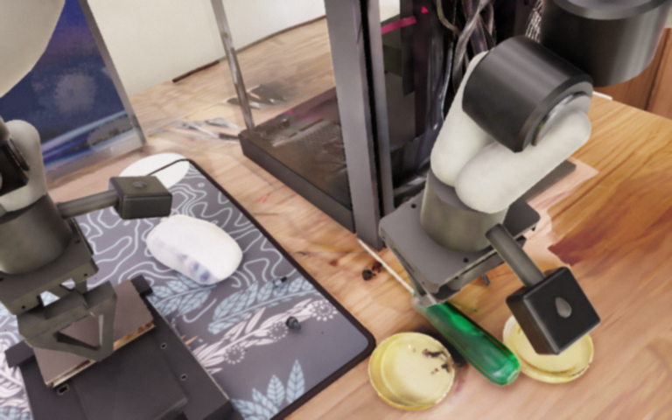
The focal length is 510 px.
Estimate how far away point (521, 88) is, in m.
0.28
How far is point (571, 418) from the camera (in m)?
0.38
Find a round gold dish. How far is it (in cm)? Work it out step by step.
Location: (408, 386)
Opposite edges: (368, 371), (454, 371)
Apparent span = 454 - 368 = 86 px
Actual span ≈ 7.1 cm
Distance = focal length · actual span / apparent span = 510 · 7.1 / 86 = 42.1 cm
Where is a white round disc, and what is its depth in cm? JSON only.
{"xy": [136, 167], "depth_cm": 71.2}
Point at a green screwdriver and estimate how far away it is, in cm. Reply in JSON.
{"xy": [485, 357], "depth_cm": 40.3}
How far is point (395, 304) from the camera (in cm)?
48.2
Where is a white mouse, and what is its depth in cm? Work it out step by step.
Location: (176, 236)
Opposite edges: (156, 226), (236, 269)
Apparent span = √((236 - 156)² + (269 - 226)²) = 91 px
Actual span ≈ 10.2 cm
Distance = focal length · actual span / apparent span = 510 · 10.2 / 91 = 57.2 cm
